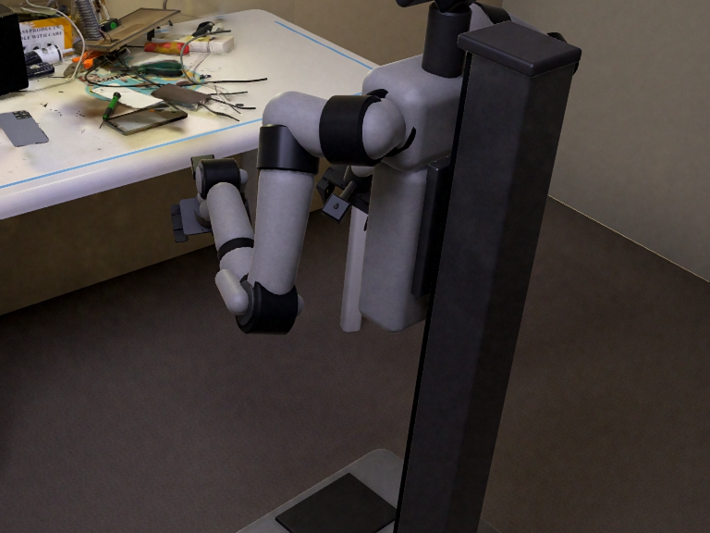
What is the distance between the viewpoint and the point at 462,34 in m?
1.453

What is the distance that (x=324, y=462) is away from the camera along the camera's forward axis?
8.343 ft

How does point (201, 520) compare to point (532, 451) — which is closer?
point (201, 520)

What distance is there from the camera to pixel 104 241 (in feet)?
9.931

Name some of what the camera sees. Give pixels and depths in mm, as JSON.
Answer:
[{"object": "green needle nose pliers", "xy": [169, 67], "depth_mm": 2552}, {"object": "brown rectangular slab", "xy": [178, 92], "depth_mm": 2435}, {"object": "grey phone back cover", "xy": [18, 133], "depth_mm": 2214}, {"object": "white rectangular panel", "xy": [141, 100], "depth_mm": 2388}]

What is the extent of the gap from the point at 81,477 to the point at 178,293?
75.8cm

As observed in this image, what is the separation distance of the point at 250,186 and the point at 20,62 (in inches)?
36.49

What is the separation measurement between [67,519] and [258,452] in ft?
1.493

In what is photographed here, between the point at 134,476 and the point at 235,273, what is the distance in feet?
3.260

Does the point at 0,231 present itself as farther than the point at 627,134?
No

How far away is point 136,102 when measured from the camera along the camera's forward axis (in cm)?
237.7

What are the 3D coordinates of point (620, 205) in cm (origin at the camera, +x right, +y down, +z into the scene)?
(85.9, -19.6, 357.0)

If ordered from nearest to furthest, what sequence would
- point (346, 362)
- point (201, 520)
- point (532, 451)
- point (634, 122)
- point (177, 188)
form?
point (201, 520)
point (532, 451)
point (346, 362)
point (177, 188)
point (634, 122)

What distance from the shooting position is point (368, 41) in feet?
11.015

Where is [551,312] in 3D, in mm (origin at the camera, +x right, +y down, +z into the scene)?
(564, 131, 3169)

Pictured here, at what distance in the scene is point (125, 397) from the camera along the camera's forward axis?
8.767ft

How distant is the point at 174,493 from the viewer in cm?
241.2

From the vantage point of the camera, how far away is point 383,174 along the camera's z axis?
5.245ft
